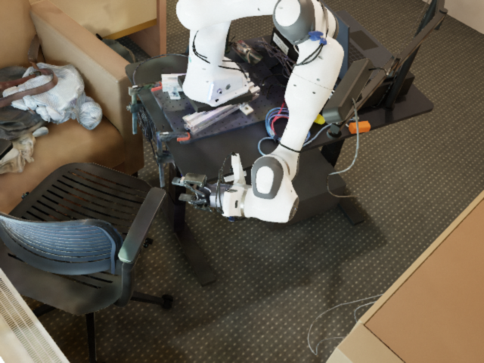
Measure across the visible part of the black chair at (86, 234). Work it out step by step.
Real span ≈ 58.1 cm
Opposite edges: (44, 178), (135, 300)
Apparent span = √((135 - 44)² + (300 - 178)²) = 152 px
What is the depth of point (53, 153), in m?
1.890
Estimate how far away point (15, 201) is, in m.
1.820
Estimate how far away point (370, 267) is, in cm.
226.3
